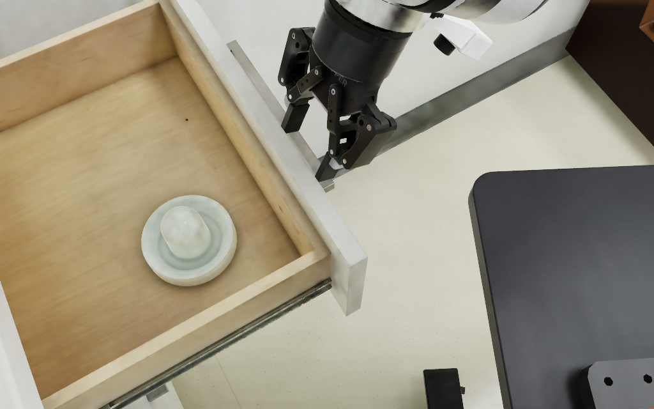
Question: what is distance of the spot at [429, 136] to the camera
Answer: About 151.5 cm.

Question: Camera-to-spot at [43, 254] range?
Answer: About 62.1 cm.

Question: Do you think the spot at [542, 333] or the spot at [106, 247] is closer to the camera?
Answer: That would be the spot at [542, 333].

Question: need distance the spot at [500, 371] to the spot at [43, 254]
Answer: 49.6 cm

